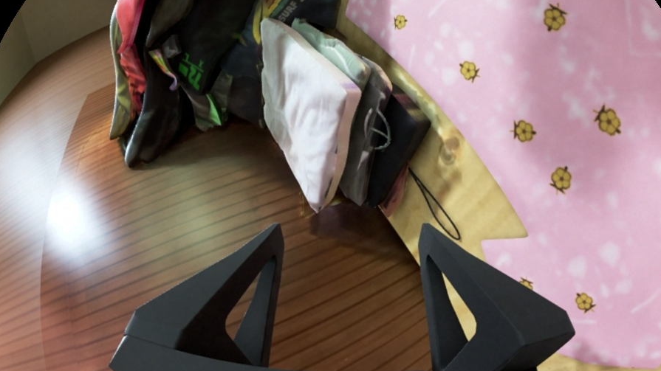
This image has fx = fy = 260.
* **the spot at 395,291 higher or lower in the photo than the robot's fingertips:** lower
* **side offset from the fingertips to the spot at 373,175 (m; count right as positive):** 0.03
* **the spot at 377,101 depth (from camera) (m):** 0.28
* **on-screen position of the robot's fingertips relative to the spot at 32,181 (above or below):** below
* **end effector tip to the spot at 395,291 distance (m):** 0.31
